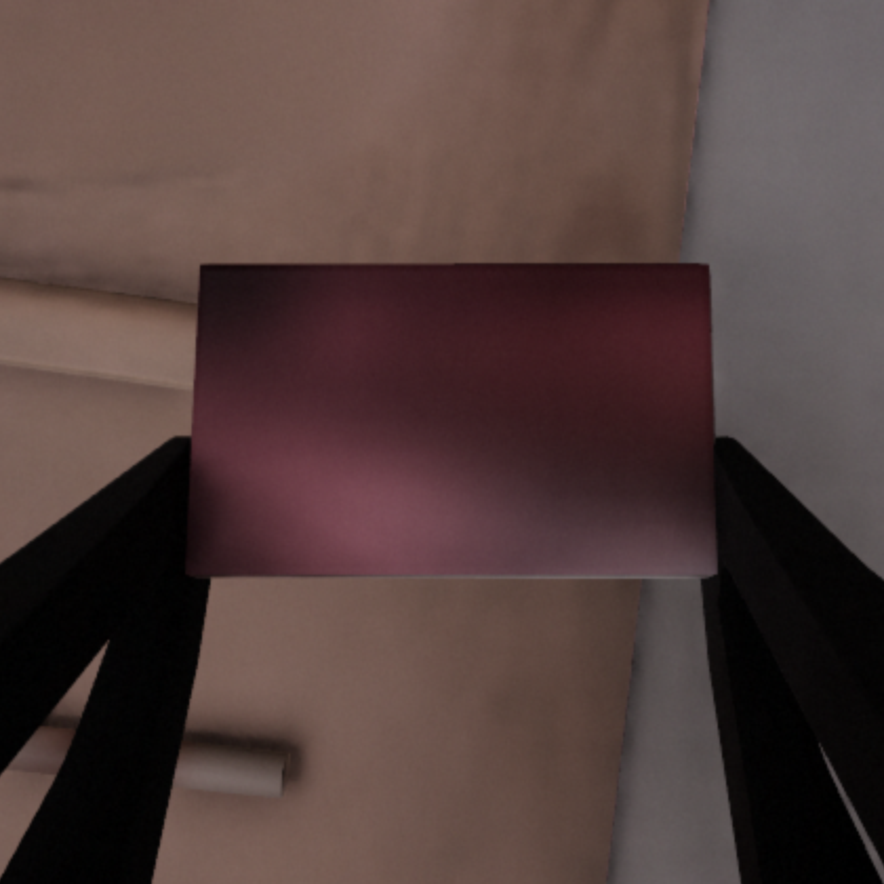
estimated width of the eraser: 0.03 m
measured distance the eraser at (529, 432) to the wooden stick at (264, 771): 0.15 m
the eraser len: 0.06 m
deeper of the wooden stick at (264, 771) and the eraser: the wooden stick
